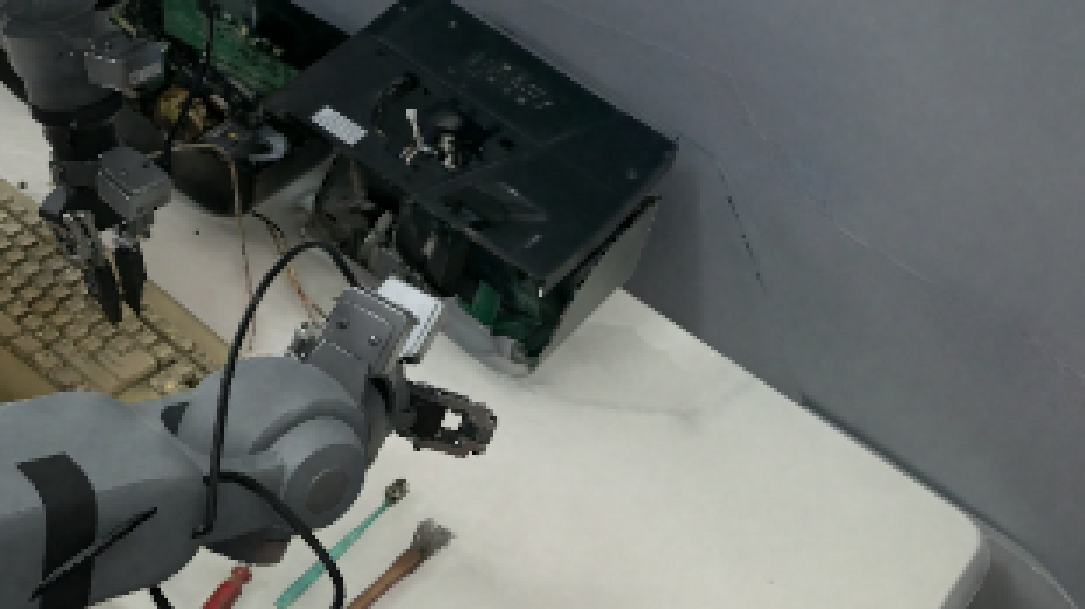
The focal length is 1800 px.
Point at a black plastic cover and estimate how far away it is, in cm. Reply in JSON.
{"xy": [526, 162], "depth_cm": 160.7}
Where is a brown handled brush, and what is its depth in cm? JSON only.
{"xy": [428, 533], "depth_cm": 148.0}
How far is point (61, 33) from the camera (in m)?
1.33
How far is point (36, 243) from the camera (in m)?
1.56
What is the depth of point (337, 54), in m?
1.62
